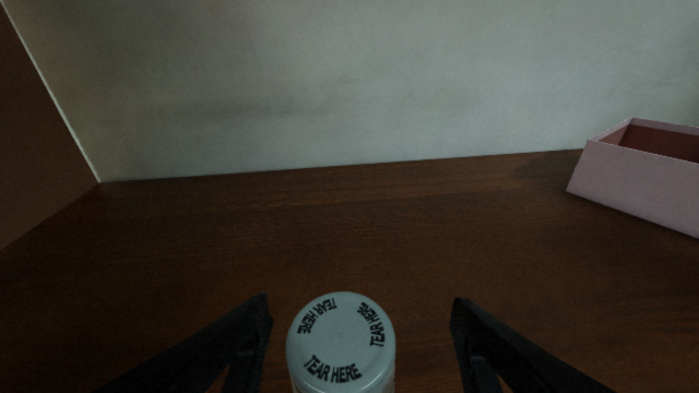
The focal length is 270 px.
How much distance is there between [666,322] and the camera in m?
0.254

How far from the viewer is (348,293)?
0.087m

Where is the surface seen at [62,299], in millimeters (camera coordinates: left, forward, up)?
(324, 303, -117)

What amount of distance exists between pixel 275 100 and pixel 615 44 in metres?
0.643

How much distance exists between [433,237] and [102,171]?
2.127 feet

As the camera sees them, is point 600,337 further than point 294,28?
No

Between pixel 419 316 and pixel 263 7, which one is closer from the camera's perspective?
pixel 419 316

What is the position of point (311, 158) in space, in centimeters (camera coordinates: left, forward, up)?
(8.0, 56.7, 8.0)

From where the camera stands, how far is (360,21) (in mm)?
447

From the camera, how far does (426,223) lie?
0.398 m

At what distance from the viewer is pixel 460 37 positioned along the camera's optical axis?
0.473m

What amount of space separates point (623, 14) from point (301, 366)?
74.0cm

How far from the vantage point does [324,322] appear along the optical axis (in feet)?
0.258

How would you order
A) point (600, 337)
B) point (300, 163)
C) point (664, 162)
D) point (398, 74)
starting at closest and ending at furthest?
point (600, 337) < point (664, 162) < point (398, 74) < point (300, 163)

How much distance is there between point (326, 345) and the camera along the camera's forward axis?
0.073 metres

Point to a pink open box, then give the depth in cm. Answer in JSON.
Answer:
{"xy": [643, 181], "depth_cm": 37.2}

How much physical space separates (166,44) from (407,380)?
576 millimetres

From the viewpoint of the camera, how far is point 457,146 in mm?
581
